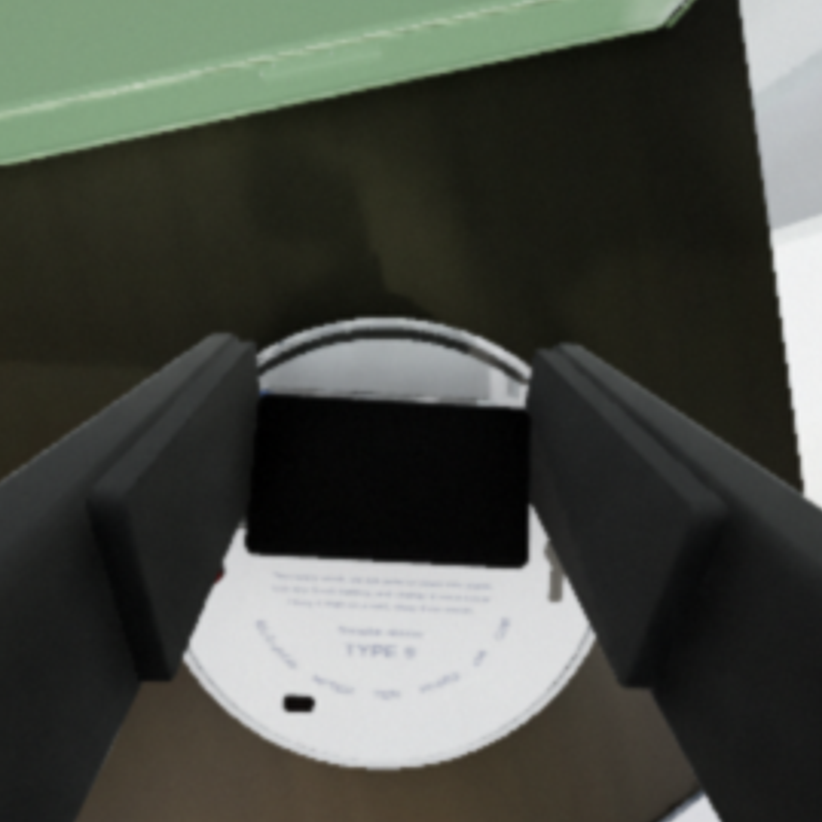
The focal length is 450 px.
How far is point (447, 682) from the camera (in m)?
0.099
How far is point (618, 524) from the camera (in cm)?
4.6
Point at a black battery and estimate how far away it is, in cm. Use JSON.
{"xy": [438, 505], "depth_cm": 7.0}
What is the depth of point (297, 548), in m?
0.069
